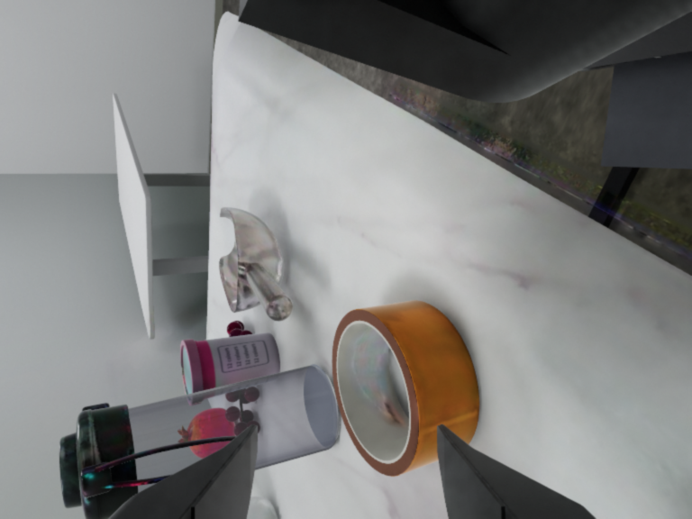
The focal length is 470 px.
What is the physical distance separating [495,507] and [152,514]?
0.090m

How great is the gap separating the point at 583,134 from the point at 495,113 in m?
0.252

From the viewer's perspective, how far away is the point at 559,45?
0.060 metres

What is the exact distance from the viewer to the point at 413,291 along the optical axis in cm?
29.5

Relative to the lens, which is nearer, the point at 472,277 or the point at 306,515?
the point at 472,277

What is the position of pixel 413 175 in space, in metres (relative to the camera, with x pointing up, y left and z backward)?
(0.053, -0.042, -0.293)

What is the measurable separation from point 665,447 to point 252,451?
0.153m

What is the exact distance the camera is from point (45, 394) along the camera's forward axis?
168.3cm

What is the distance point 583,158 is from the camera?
95.5 centimetres

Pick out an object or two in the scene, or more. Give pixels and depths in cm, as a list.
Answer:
- silver metal scoop (248, 272): 43.1 cm
- orange tape roll (388, 448): 28.2 cm

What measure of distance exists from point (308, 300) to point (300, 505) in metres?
0.243

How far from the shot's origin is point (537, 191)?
8.87 inches

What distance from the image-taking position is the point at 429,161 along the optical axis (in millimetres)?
284

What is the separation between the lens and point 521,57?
0.063 m

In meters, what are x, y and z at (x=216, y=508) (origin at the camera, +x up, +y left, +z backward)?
(-0.075, 0.039, -0.140)

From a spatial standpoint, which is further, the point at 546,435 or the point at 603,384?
the point at 546,435

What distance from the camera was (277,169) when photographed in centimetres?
48.3

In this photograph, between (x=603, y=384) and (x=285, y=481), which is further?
(x=285, y=481)
